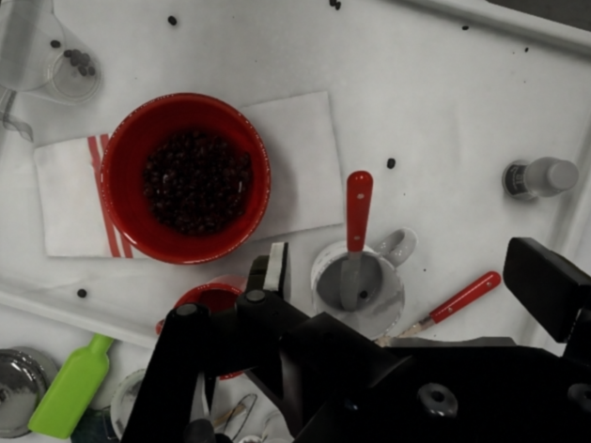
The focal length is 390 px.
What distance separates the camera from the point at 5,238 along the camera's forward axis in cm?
44.2

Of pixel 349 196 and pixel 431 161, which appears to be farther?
pixel 431 161

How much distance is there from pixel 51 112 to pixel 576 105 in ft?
1.878

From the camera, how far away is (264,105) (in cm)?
42.0

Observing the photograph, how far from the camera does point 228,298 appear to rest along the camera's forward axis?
43.3 centimetres

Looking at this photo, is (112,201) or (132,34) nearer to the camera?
(112,201)

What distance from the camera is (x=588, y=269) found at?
42.7 cm

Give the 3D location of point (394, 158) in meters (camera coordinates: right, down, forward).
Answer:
(0.108, -0.069, 0.423)

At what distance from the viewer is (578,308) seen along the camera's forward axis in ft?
0.384

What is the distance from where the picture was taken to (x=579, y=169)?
411 mm

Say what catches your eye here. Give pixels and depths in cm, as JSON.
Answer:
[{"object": "knife", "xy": [364, 196], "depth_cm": 26.2}, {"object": "grey bottle", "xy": [521, 186], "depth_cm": 39.4}, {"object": "red bowl", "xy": [178, 119], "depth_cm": 39.8}]

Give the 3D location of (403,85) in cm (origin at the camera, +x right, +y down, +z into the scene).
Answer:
(11.7, -14.7, 41.9)

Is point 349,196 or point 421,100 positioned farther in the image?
point 421,100

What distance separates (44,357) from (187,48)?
1.257ft

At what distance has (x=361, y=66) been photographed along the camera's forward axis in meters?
0.420

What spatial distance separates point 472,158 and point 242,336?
38.9 cm

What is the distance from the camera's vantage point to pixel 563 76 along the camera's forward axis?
0.413 metres

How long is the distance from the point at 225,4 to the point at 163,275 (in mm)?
306
